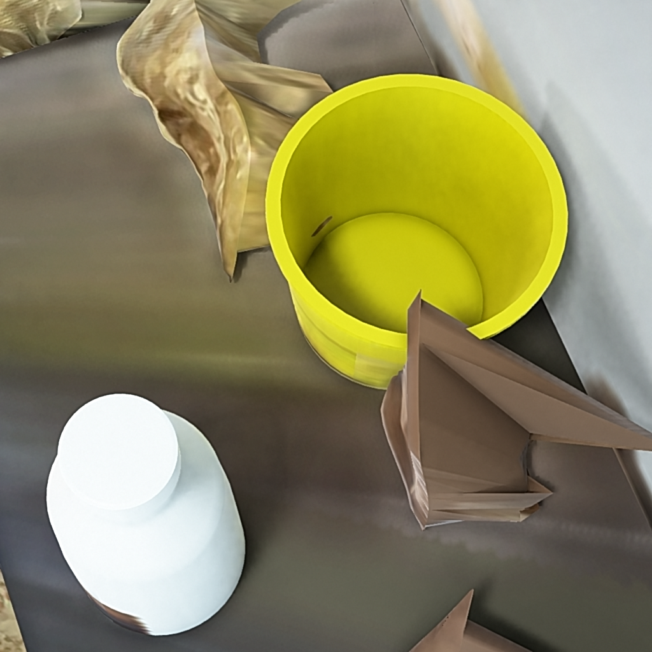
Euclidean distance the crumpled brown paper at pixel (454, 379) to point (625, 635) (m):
0.142
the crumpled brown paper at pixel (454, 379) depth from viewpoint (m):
0.448
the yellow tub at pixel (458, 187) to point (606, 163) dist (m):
0.094
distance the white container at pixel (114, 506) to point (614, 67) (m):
0.220
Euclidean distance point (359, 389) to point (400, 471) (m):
0.046
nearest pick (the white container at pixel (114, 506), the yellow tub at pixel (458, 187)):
white container
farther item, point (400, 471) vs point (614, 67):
point (400, 471)
